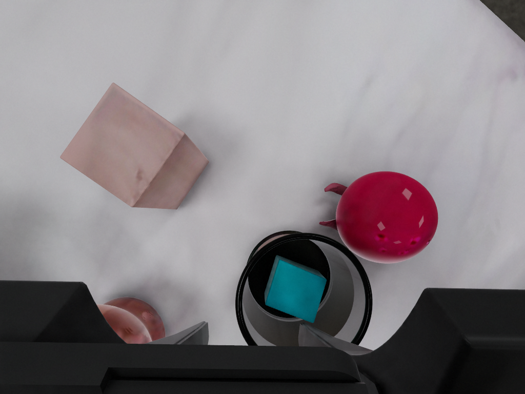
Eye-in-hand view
If I'm looking through this camera, how far away is the pink wooden block at [148, 165] (centimetres)? Tell me briefly.
Around 19.9 cm.
What would you say the width of the teal cube at [297, 295] is (centimetres)? Tell me briefly.
roughly 4.8 cm
Quick check: width of the pink wooden block at [148, 165] (centimetres)? Tell me briefly.
I'd put it at 6.0 cm.
